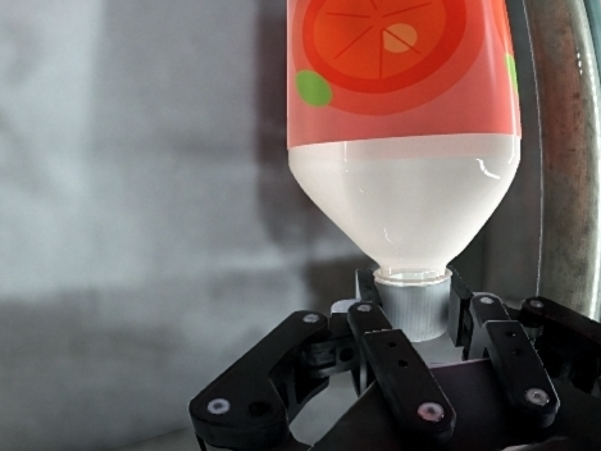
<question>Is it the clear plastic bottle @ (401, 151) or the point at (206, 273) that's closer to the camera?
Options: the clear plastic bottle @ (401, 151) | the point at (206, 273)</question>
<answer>the clear plastic bottle @ (401, 151)</answer>
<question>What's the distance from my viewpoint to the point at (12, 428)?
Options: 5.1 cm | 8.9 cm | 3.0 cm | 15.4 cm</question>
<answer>8.9 cm</answer>
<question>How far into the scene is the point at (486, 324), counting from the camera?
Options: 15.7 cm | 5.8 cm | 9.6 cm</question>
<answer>9.6 cm</answer>
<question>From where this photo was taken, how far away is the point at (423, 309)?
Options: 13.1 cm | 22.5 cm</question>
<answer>13.1 cm</answer>
